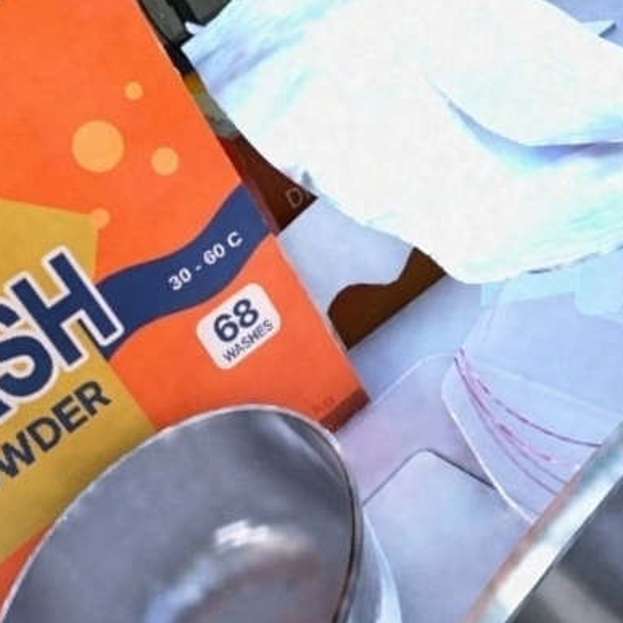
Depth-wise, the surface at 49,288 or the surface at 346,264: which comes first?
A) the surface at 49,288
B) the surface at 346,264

A)

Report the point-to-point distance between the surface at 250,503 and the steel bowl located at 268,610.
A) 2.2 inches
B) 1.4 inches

B)

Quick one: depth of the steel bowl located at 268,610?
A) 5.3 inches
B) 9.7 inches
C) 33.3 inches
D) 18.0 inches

B)

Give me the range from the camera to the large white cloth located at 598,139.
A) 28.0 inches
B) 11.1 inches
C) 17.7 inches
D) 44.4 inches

B)

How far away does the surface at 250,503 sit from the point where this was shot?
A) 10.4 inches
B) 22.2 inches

A)

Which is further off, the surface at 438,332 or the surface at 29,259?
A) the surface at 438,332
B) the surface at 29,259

A)

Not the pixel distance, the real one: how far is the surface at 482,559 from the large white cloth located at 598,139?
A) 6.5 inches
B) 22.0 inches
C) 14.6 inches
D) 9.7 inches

A)

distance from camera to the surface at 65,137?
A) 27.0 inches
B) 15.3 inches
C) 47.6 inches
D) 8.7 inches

D)

